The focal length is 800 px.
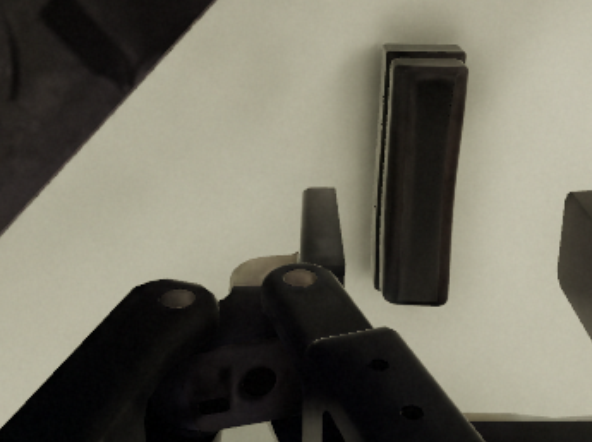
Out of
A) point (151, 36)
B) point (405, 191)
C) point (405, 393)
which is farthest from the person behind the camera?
point (151, 36)

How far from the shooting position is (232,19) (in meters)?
0.201

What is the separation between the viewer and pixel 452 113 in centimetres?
18.9

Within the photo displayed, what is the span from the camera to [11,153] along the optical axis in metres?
1.031

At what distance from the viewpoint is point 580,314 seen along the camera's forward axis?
0.158 m

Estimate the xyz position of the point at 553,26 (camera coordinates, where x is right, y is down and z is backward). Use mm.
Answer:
(65, -49, -201)

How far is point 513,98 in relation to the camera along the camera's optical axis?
20.9 centimetres

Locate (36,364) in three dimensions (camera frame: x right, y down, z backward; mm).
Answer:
(-77, 43, -244)

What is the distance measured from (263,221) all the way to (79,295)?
0.191 feet

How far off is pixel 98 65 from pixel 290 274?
3.007 ft

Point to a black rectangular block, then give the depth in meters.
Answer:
[426, 215], 0.200 meters

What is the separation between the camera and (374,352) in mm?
98

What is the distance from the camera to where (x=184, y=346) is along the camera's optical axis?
4.40 inches

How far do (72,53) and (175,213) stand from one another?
818 mm

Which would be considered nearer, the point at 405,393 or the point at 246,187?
the point at 405,393

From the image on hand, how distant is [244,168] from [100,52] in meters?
0.815

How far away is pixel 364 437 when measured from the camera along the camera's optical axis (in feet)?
0.282

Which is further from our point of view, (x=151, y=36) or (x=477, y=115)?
(x=151, y=36)
